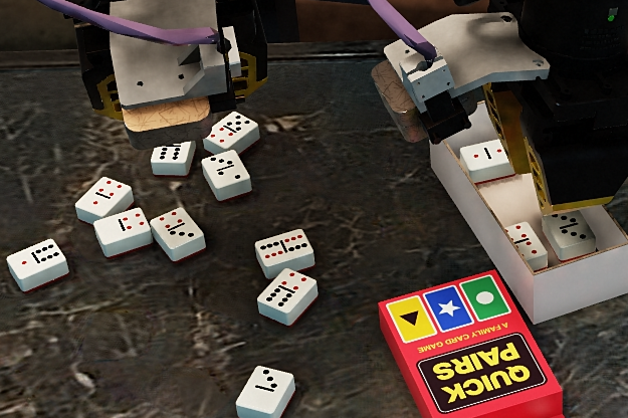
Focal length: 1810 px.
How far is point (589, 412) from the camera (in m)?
0.94
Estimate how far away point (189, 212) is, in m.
1.07
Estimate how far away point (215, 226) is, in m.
1.06
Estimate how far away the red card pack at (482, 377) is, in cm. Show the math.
True size ≈ 7.0 cm
Opposite edges: (418, 408), (539, 350)
Apparent size = √((539 − 418)² + (408 − 350)²) = 134 px
Distance from the camera = focal length × true size / apparent size = 1810 × 7.0 / 134 = 94.6 cm
